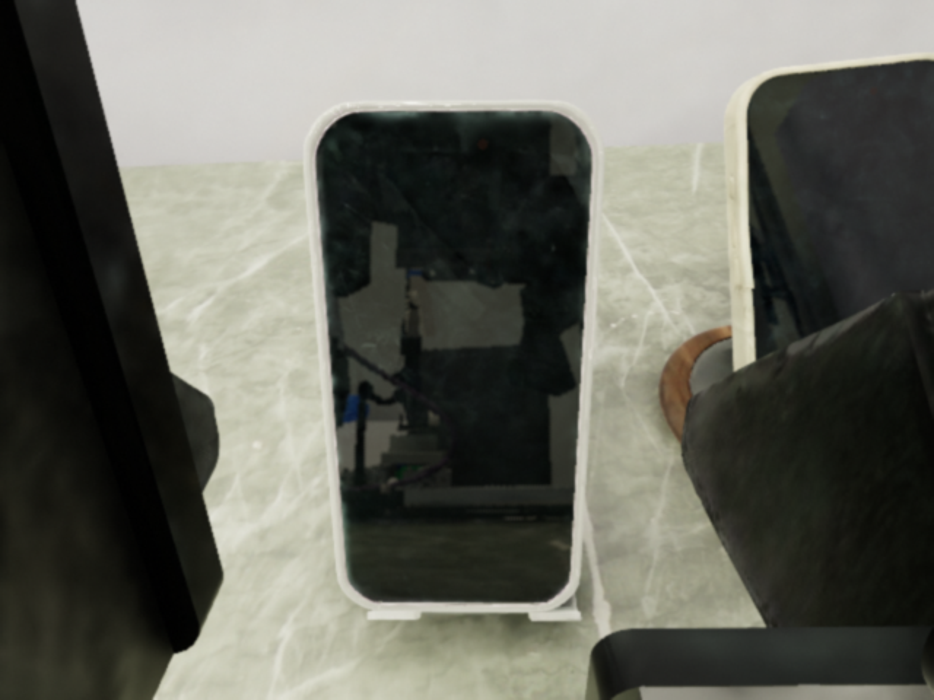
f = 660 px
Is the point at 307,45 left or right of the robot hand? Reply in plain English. Left, judging by the image.
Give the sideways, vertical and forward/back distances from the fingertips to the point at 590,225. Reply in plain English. Move 34 millimeters to the right, 10 millimeters up and 63 millimeters forward.
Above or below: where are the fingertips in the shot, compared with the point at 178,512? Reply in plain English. In the shot, the fingertips are above the point at 178,512.
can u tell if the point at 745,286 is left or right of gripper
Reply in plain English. Right for the point at 745,286.
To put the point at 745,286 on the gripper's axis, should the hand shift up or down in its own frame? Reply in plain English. In the end effector's frame, the vertical direction toward the point at 745,286 is down.
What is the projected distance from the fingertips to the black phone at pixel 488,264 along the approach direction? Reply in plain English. Still 63 millimeters.
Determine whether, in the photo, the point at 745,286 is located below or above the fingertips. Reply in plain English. The point at 745,286 appears above the fingertips in the photo.
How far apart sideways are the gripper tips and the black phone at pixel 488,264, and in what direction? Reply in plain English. That's 8 millimeters to the right.
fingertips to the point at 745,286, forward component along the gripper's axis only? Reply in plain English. That'd be 102 millimeters.
